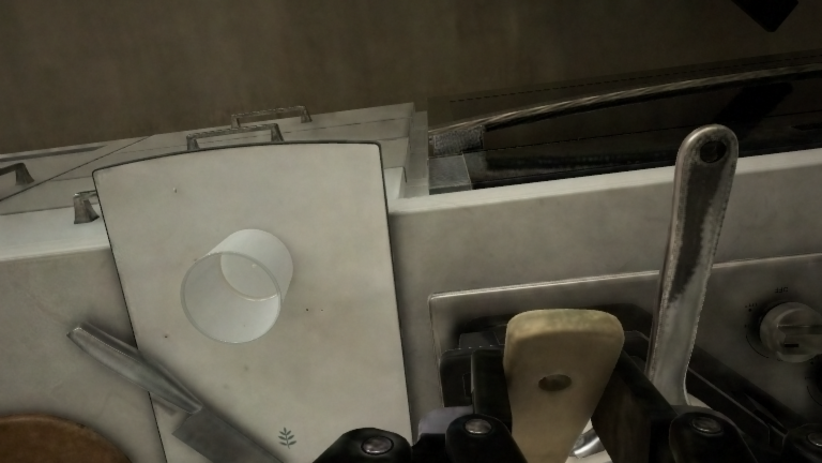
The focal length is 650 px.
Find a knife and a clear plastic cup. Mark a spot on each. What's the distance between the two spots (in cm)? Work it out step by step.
Knife: pixel (102, 348), depth ≈ 50.9 cm
Clear plastic cup: pixel (247, 266), depth ≈ 49.6 cm
Offset across the image ≈ 13.4 cm
Depth offset = 50.9 - 49.6 = 1.3 cm
Distance = √(offset across the image² + depth offset²) = √(13.4² + 1.3²) = 13.5 cm
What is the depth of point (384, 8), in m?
1.336
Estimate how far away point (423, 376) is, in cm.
53.6
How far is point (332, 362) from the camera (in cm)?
52.4
